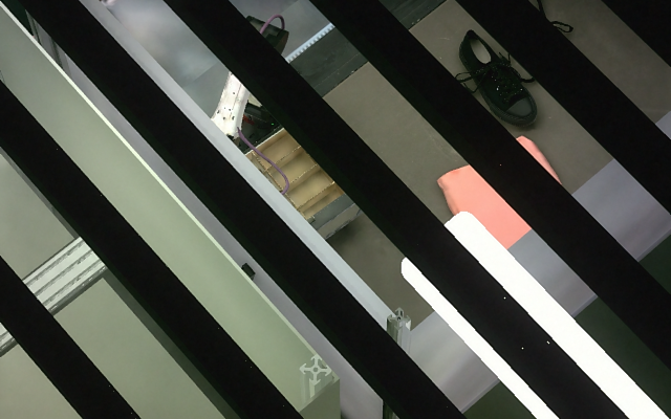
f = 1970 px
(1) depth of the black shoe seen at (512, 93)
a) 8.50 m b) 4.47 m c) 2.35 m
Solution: b
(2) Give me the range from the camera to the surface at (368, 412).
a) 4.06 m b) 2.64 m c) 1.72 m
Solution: a
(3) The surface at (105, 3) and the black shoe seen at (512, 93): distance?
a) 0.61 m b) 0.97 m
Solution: b
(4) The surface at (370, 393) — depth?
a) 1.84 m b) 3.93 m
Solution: b
